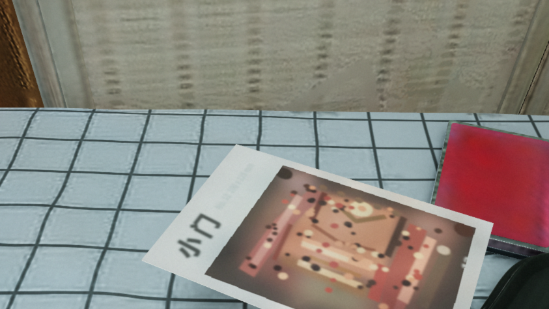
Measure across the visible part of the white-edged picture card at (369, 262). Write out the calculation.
True span ≈ 13.8 cm
Endpoints: (196, 193), (471, 303)
Apparent span = sqrt((471 - 196)^2 + (303 - 193)^2) = 296 px
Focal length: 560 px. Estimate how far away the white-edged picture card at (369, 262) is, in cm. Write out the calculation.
Distance from the camera = focal length * true span / apparent span = 560 * 13.8 / 296 = 26.1 cm
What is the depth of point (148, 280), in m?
0.347
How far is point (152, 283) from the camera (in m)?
0.346
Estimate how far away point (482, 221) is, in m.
0.266
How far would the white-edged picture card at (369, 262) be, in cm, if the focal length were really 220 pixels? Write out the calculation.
Distance from the camera = focal length * true span / apparent span = 220 * 13.8 / 296 = 10.3 cm
